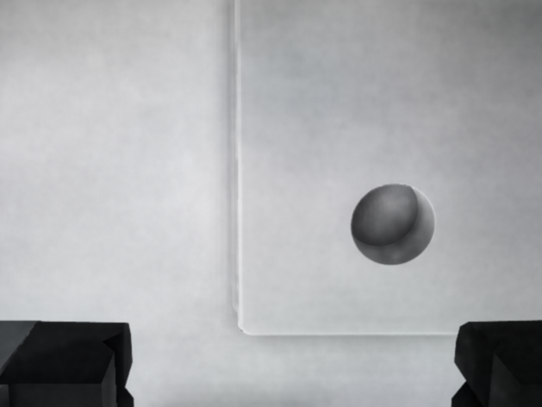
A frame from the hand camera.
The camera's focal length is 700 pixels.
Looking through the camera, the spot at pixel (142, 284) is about 158mm away.
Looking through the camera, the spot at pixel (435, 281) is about 146mm away.
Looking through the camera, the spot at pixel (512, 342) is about 71mm away.
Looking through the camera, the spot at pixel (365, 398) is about 166mm away.
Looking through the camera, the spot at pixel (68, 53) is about 146mm away.
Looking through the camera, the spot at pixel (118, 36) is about 146mm away.
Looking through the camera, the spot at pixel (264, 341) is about 162mm away.
